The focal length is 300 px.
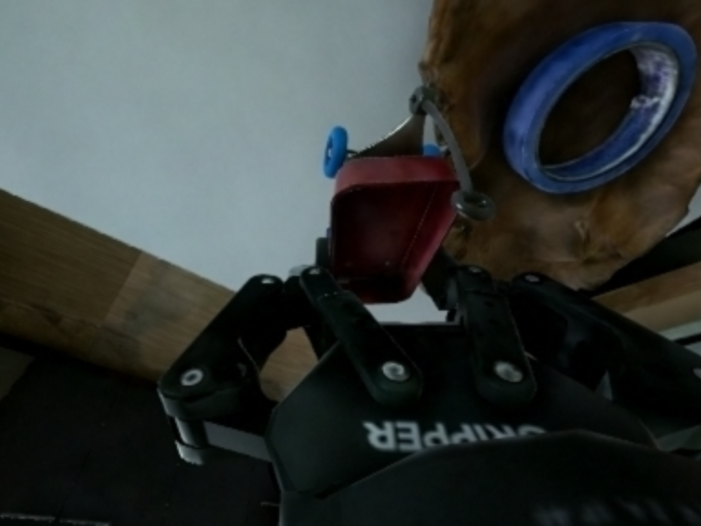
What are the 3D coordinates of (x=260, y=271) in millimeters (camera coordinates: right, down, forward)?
(-95, 8, 300)

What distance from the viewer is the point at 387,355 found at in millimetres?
75

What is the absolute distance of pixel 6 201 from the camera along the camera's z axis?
2.888ft

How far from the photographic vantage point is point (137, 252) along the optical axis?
1087 mm

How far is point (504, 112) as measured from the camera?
8.83 inches

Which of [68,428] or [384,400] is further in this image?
[68,428]

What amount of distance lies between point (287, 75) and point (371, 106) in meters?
0.062

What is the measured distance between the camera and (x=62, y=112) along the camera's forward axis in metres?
0.185

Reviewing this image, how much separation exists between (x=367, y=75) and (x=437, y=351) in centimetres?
19.3

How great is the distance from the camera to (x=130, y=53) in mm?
174

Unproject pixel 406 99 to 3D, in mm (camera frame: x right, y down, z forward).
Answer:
(36, -115, 222)

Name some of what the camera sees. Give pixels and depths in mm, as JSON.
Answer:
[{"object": "blue tape roll", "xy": [658, 79], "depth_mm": 216}, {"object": "red toy wagon", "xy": [413, 194], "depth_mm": 136}]

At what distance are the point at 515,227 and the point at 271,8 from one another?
24.8 centimetres

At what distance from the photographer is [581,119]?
24.1 cm

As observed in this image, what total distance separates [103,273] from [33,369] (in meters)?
0.667

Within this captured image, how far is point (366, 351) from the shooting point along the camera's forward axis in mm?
76

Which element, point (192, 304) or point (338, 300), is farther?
point (192, 304)

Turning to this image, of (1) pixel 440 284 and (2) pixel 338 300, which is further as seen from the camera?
(1) pixel 440 284
